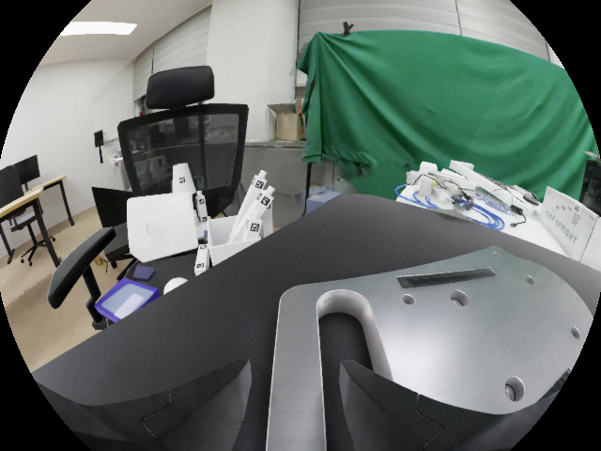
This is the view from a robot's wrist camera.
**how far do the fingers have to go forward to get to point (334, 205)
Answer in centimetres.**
Point (334, 205): 22.9 cm.

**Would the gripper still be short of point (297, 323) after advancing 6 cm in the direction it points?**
No.

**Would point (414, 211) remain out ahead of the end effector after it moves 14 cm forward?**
Yes.

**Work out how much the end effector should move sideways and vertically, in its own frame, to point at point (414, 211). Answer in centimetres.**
Aligning the claw with point (414, 211) in the tool frame takes 17.5 cm to the right and 9.5 cm up.

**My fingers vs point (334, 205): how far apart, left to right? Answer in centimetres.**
I'd say 5.1 cm to the right.

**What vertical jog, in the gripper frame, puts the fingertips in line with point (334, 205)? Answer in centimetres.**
For the arm to point straight at point (334, 205), its up/down shift in gripper coordinates is 10.5 cm up.

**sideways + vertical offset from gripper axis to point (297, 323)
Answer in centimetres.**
About 0.0 cm to the right and 1.0 cm up.

